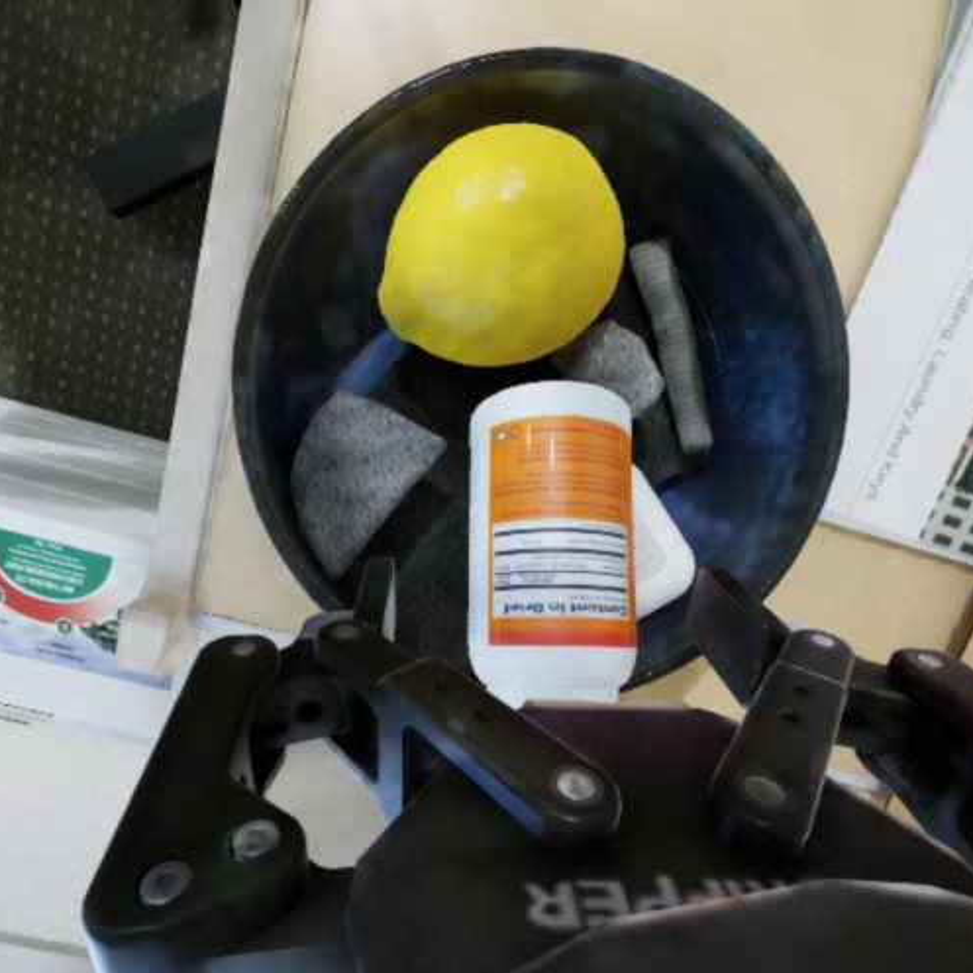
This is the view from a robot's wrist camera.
Question: 0.05 metres forward along the gripper axis — would that still leave it short of the booklet at 954,28?
Answer: Yes.

Question: Which vertical adjustment, up or down in the camera picture, aims the jaws straight at the booklet at 954,28?
Answer: up

Question: The yellow lemon — how far ahead of the fingertips along the approach axis (m)? Number only.
Answer: 0.012

Question: Q: fingertip offset to the surface at 603,393 in gripper frame (m)?
Answer: right by 0.017, up by 0.052, forward by 0.006

Question: Tell the distance of the fingers tips to the surface at 528,358. Use m. Number only.
Answer: 0.068

Question: Gripper vs the yellow lemon in the camera picture: move up or move down to point straight at it?
Answer: up

